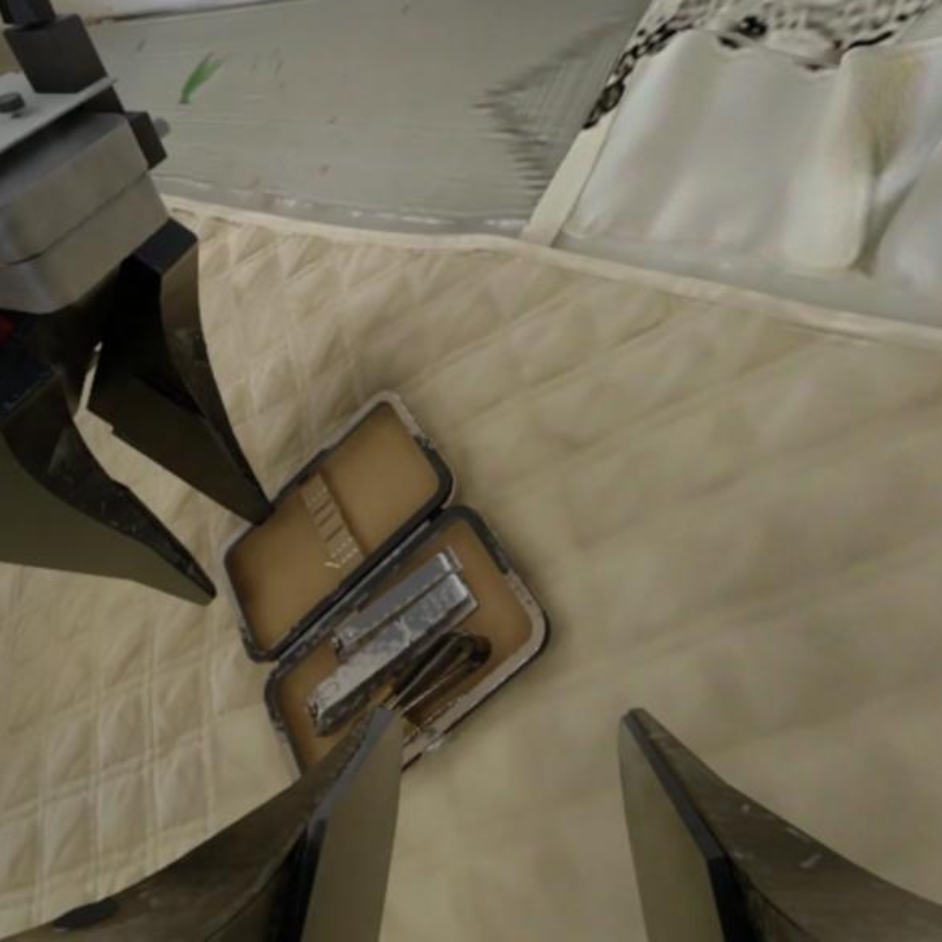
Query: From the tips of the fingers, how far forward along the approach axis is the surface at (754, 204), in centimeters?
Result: 17.2 cm
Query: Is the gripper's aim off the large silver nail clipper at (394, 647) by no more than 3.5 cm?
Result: no
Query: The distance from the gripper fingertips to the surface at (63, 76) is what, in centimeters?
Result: 15.7 cm
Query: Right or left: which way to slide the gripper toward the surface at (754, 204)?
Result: right
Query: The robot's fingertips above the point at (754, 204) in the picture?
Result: no
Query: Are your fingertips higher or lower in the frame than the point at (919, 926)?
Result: higher
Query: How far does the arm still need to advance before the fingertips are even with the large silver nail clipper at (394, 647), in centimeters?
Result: 7.0 cm
